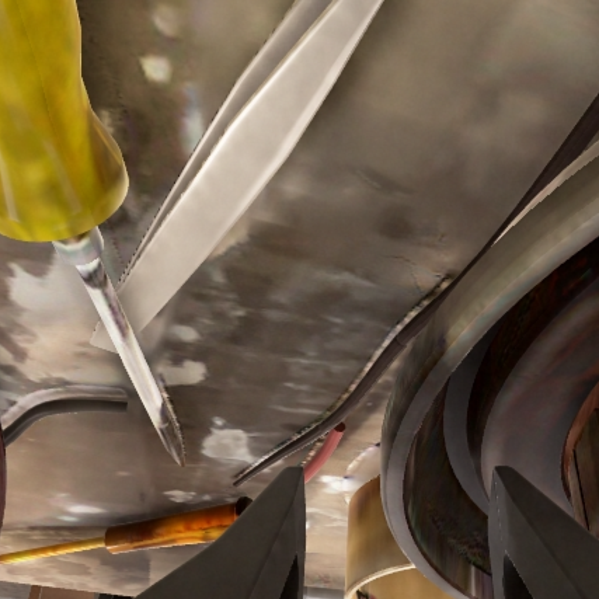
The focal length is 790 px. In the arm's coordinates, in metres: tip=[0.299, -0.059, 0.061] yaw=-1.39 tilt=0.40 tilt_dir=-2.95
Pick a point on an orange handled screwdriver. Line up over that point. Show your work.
Orange handled screwdriver: pixel (185, 532)
Going straight down, the gripper lands at: (397, 479)
Gap right in the image ≈ -0.062 m
Gap up in the image ≈ -0.110 m
Image right, in the arm's axes = (cos(yaw), sin(yaw)) = (cos(-1.39), sin(-1.39)) = (0.180, -0.984)
Image up, in the arm's axes = (-sin(yaw), cos(yaw)) = (0.984, 0.180)
Move = gap right * image right + gap up * image up = -0.062 * (0.180, -0.984) + (-0.110) * (0.984, 0.180) = (-0.119, 0.041) m
Goal = tip + move = (0.299, -0.059) + (-0.119, 0.041) = (0.180, -0.018) m
Distance to move = sqrt((-0.119)^2 + 0.041^2) = 0.126 m
Lined up already (within 0.02 m)? 0.126 >= 0.02, so no
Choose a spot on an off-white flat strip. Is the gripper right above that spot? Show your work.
Off-white flat strip: pixel (326, 31)
Going straight down, the gripper lands at: (397, 479)
Gap right in the image ≈ -0.011 m
Gap up in the image ≈ 0.063 m
Image right, in the arm's axes = (cos(yaw), sin(yaw)) = (cos(-1.39), sin(-1.39)) = (0.180, -0.984)
Image up, in the arm's axes = (-sin(yaw), cos(yaw)) = (0.984, 0.180)
Move = gap right * image right + gap up * image up = -0.011 * (0.180, -0.984) + 0.063 * (0.984, 0.180) = (0.060, 0.022) m
Goal = tip + move = (0.299, -0.059) + (0.060, 0.022) = (0.359, -0.037) m
Distance to move = sqrt(0.060^2 + 0.022^2) = 0.064 m
Lined up (within 0.02 m)? 0.064 >= 0.02, so no
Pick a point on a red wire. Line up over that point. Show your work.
Red wire: pixel (331, 441)
Going straight down, the gripper lands at: (397, 479)
Gap right in the image ≈ -0.015 m
Gap up in the image ≈ -0.063 m, ignoring height (the point only appears above the landing spot because of the viewpoint)
Image right, in the arm's axes = (cos(yaw), sin(yaw)) = (cos(-1.39), sin(-1.39)) = (0.180, -0.984)
Image up, in the arm's axes = (-sin(yaw), cos(yaw)) = (0.984, 0.180)
Move = gap right * image right + gap up * image up = -0.015 * (0.180, -0.984) + (-0.063) * (0.984, 0.180) = (-0.065, 0.003) m
Goal = tip + move = (0.299, -0.059) + (-0.065, 0.003) = (0.234, -0.056) m
Distance to move = sqrt((-0.065)^2 + 0.003^2) = 0.065 m
Lined up already (within 0.02 m)? 0.065 >= 0.02, so no
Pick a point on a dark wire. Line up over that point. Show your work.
Dark wire: pixel (585, 131)
Going straight down, the gripper lands at: (397, 479)
Gap right in the image ≈ 0.032 m
Gap up in the image ≈ 0.038 m
Image right, in the arm's axes = (cos(yaw), sin(yaw)) = (cos(-1.39), sin(-1.39)) = (0.180, -0.984)
Image up, in the arm's axes = (-sin(yaw), cos(yaw)) = (0.984, 0.180)
Move = gap right * image right + gap up * image up = 0.032 * (0.180, -0.984) + 0.038 * (0.984, 0.180) = (0.043, -0.025) m
Goal = tip + move = (0.299, -0.059) + (0.043, -0.025) = (0.342, -0.084) m
Distance to move = sqrt(0.043^2 + (-0.025)^2) = 0.050 m
Lined up already (within 0.02 m)? 0.050 >= 0.02, so no
